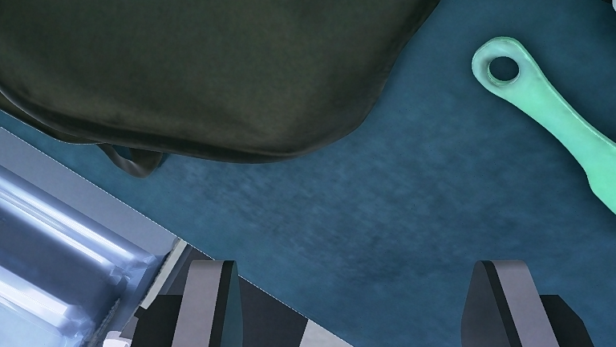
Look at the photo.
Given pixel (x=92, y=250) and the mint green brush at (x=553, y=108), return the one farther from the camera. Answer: Pixel (x=92, y=250), I'd say.
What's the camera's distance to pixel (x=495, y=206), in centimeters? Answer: I'd estimate 39.2 cm.
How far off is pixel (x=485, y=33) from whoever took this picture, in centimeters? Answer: 32.5 cm, roughly.
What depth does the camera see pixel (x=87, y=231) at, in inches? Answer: Pixel (x=87, y=231) sits about 23.8 in away.
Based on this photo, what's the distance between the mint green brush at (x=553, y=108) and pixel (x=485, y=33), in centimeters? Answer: Somewhere around 5.3 cm.
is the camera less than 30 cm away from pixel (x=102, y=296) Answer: no
